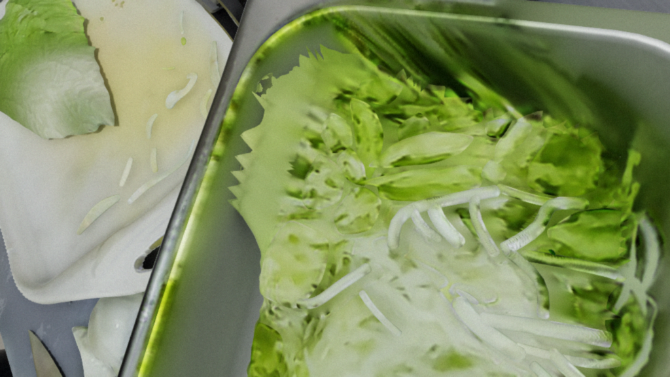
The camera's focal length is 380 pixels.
[request] Guess how far the spot at pixel x=223, y=82 is from the lens. Tell me briefly.
[reply] The spot at pixel x=223, y=82 is at a depth of 21.5 centimeters.
[request] distance from camera to the spot at pixel x=504, y=312? Tell me briefly.
[reply] The spot at pixel x=504, y=312 has a depth from the camera of 19.9 centimeters.
[request] Give the depth of the spot at pixel x=145, y=143 relative to the camera. Tell me briefly.
[reply] The spot at pixel x=145, y=143 sits 32.8 centimeters from the camera.
[request] Guess how far the spot at pixel x=89, y=23 is from the lens. Tell me briefly.
[reply] The spot at pixel x=89, y=23 has a depth from the camera of 37.3 centimeters.
